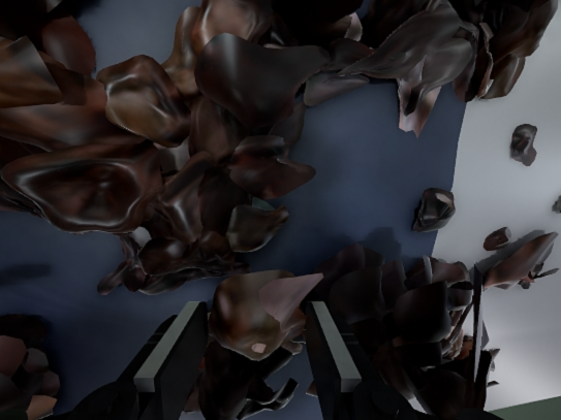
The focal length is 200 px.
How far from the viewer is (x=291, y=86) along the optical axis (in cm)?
12.6

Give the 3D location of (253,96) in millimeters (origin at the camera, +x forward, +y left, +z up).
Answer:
(114, 16, 62)

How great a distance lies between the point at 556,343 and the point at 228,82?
544mm

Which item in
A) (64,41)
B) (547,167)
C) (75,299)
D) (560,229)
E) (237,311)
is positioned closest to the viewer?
(237,311)

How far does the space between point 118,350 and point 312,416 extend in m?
0.23

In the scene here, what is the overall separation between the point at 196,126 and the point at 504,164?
0.28 m

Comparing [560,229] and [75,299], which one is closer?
[75,299]

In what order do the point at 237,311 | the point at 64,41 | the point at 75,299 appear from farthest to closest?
the point at 75,299, the point at 64,41, the point at 237,311

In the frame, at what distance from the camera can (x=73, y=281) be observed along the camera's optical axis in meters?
0.14

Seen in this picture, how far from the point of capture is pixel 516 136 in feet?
0.67

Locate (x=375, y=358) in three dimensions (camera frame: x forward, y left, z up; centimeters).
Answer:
(12.1, -5.5, -8.9)

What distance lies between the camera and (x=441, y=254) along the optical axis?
8.62 inches

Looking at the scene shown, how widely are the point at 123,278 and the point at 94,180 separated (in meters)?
0.08

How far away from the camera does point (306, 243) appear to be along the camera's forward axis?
17.6 centimetres

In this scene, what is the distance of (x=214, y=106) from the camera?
0.13m

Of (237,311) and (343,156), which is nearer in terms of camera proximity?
(237,311)

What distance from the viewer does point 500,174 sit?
0.21 m

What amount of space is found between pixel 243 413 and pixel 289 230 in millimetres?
138

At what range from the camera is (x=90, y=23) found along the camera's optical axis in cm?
11.0

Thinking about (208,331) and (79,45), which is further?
(79,45)

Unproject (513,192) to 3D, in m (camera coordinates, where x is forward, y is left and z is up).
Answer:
(0.223, -0.233, 0.016)

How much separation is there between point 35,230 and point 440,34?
0.975 ft

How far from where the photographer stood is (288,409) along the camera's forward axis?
0.22 m
